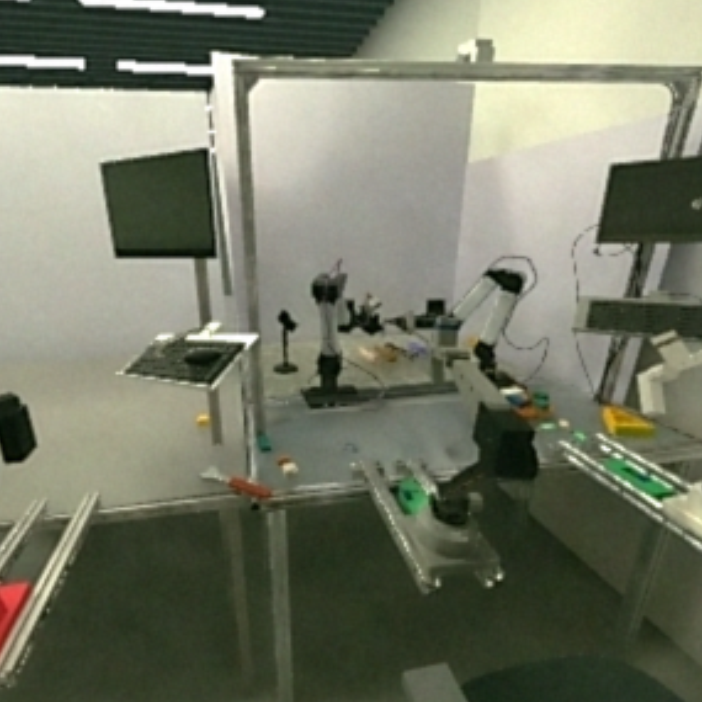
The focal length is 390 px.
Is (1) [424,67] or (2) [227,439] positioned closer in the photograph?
(1) [424,67]

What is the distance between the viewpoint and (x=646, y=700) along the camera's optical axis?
0.814 m

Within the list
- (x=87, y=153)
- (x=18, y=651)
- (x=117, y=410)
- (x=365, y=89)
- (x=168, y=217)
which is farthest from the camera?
(x=365, y=89)

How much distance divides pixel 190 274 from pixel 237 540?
1.348 metres

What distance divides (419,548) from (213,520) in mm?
1438

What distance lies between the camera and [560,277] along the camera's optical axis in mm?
1670

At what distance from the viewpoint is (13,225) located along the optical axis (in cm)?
152.0

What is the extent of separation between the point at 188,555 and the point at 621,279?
1.935m

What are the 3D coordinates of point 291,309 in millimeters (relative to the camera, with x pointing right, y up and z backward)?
(-359, 222, -2060)

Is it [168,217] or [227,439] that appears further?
[227,439]

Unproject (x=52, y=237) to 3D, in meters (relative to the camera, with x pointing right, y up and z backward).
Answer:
(-1.382, 0.518, -1.586)

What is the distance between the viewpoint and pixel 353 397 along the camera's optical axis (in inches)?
53.89

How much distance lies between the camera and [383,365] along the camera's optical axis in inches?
69.38

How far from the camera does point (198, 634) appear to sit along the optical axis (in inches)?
49.85

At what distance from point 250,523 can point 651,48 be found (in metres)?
2.284

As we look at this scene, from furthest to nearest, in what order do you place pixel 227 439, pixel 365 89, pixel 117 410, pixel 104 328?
pixel 365 89 > pixel 104 328 > pixel 117 410 > pixel 227 439

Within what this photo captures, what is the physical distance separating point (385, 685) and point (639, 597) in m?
0.818

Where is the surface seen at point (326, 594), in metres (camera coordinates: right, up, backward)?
(-0.126, -0.930, -1.479)

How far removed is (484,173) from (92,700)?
2.540 metres

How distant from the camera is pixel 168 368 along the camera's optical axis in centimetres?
76.1

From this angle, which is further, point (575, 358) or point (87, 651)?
point (575, 358)

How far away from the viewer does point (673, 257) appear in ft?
4.592

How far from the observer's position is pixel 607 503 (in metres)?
1.665
